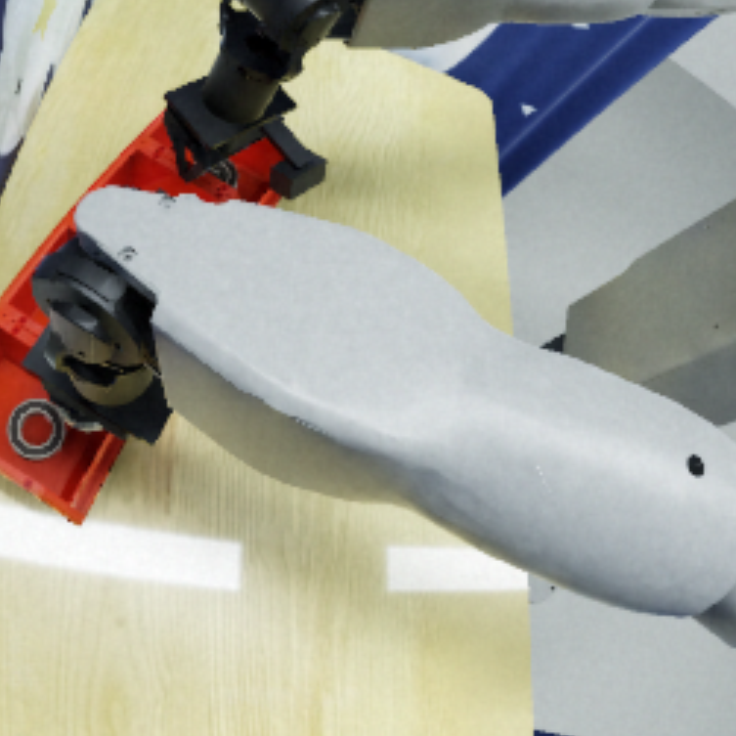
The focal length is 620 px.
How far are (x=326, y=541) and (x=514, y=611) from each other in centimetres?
23.8

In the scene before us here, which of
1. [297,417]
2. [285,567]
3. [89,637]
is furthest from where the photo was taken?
[285,567]

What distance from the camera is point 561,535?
23.3 cm

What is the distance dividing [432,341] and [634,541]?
0.116 m

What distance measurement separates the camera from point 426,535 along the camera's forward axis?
63.8cm

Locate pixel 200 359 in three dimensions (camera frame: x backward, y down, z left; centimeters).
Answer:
(-22.1, -0.4, 6.1)

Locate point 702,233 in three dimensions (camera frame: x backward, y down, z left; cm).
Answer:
(-60.8, -15.5, -36.7)

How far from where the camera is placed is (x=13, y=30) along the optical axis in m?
0.433

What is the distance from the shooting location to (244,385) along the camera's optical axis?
0.219m

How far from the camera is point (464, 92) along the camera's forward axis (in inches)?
36.47

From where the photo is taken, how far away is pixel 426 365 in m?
0.236

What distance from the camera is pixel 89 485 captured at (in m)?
0.494

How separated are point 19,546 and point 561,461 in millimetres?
465

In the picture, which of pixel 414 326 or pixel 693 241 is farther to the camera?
pixel 693 241

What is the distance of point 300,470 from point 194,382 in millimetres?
60

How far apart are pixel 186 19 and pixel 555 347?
0.693 meters

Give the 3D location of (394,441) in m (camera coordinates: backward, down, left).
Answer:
(-0.223, 0.027, -0.009)

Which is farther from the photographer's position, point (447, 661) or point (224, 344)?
point (447, 661)

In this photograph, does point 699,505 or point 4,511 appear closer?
point 699,505

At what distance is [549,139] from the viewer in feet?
3.520

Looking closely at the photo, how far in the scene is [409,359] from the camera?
23.5 cm

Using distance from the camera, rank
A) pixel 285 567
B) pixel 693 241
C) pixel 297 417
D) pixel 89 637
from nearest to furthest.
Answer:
pixel 297 417
pixel 89 637
pixel 285 567
pixel 693 241

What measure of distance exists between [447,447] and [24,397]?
1.458 feet
